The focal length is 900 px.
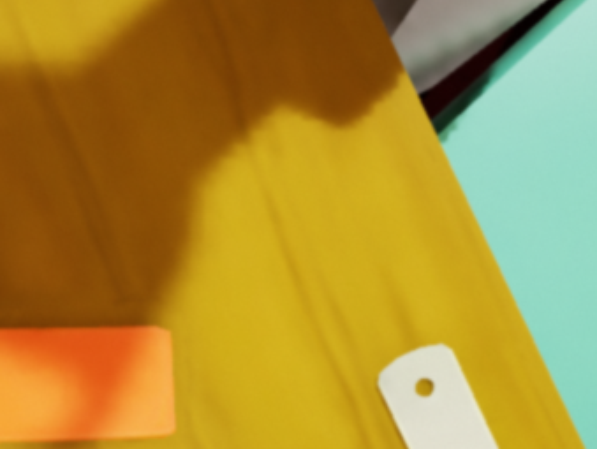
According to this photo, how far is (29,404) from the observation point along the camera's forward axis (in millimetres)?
288

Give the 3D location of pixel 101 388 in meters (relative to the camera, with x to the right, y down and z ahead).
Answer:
(-0.064, 0.053, 0.288)

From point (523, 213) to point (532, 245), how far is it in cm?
2.1

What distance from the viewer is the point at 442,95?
3.365 ft

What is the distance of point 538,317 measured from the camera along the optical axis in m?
0.59

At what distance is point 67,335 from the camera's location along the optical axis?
0.945 ft

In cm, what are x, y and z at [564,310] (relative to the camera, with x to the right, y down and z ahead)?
(17.3, 5.7, 58.7)

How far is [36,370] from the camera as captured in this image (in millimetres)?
288

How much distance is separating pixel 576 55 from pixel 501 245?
129mm

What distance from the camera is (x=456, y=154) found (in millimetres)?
582

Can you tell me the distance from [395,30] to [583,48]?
0.851ft

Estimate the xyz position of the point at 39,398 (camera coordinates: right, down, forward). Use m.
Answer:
(-0.084, 0.057, 0.288)

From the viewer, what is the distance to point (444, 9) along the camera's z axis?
378 millimetres

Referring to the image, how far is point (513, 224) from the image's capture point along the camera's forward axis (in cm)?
58.5

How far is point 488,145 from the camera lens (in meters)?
0.58

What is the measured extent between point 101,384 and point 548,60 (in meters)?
0.40
